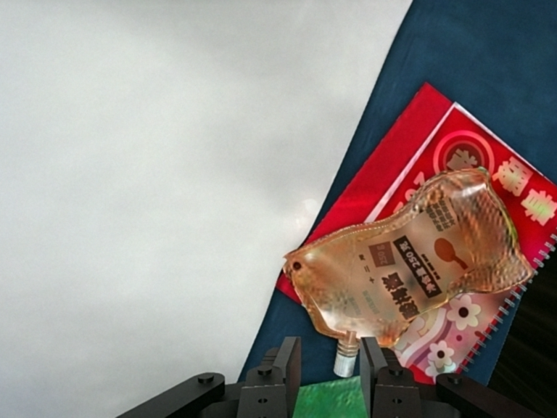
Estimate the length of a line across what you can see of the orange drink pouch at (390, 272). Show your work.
Real size ≈ 17.8 cm
Endpoints: (308, 313), (509, 214)
Size in pixels = √((509 − 308)² + (313 − 214)²) = 224 px
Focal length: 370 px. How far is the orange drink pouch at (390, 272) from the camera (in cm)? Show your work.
Distance = focal length × real size / size in pixels = 370 × 17.8 / 224 = 29.4 cm
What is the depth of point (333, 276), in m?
0.295
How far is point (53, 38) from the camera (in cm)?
27.6
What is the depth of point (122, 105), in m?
0.284
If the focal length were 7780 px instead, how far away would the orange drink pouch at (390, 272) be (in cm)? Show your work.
Distance = focal length × real size / size in pixels = 7780 × 17.8 / 224 = 618.2 cm
